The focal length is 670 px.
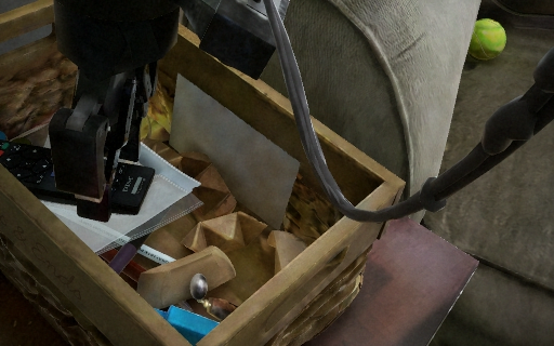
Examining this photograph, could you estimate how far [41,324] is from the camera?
45.6 centimetres

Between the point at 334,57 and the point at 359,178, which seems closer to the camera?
the point at 359,178

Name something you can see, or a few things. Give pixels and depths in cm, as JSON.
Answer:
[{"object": "grey rectangular card", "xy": [201, 116], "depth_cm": 53.0}]

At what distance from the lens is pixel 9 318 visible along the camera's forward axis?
1.493 ft

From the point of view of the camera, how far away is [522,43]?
43.75 inches

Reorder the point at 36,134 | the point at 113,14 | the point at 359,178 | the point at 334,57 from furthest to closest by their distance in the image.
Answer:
1. the point at 334,57
2. the point at 36,134
3. the point at 359,178
4. the point at 113,14

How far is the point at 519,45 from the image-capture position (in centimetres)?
110.5

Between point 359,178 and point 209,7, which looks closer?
point 209,7

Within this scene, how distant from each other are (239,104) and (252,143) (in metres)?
0.03

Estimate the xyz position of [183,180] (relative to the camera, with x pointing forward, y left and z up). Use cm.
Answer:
(50.6, 7.1, -0.5)

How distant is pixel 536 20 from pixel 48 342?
1.03m

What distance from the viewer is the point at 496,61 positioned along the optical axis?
41.51 inches

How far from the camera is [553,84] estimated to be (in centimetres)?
11.6

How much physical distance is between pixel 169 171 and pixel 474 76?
2.117ft

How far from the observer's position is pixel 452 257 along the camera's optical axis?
56.0 centimetres

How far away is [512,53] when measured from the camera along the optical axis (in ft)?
3.55

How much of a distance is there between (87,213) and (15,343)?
0.320ft

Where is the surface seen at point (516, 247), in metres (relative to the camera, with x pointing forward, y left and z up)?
(0.774, -0.277, -0.086)
